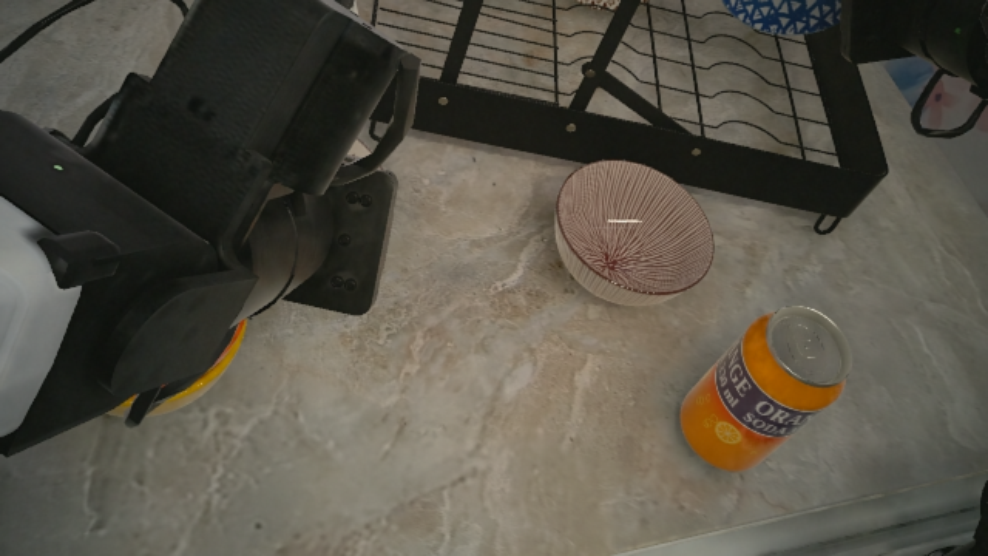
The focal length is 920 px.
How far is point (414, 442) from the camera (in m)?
0.56
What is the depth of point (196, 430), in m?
0.53
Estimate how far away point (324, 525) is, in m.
0.52
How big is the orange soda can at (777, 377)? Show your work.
Physical size ~ 12.0 cm
Edges: (699, 456), (832, 322)
Apparent size = sqrt((832 - 699)**2 + (456 - 322)**2) = 189 px
